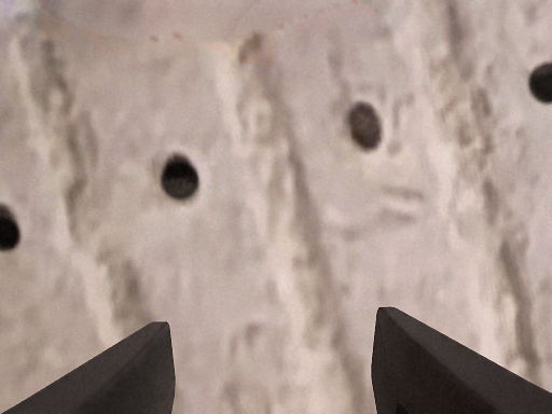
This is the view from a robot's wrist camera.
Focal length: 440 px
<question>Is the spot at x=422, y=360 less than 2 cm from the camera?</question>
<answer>no</answer>
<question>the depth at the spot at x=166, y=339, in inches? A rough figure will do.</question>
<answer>about 3 in</answer>
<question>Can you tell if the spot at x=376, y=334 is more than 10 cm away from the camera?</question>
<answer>no</answer>
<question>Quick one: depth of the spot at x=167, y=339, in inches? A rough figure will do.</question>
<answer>about 3 in</answer>
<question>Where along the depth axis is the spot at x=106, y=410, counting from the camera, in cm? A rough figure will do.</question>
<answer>about 5 cm</answer>
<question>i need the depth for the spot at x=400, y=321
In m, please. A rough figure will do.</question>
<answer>about 0.06 m</answer>
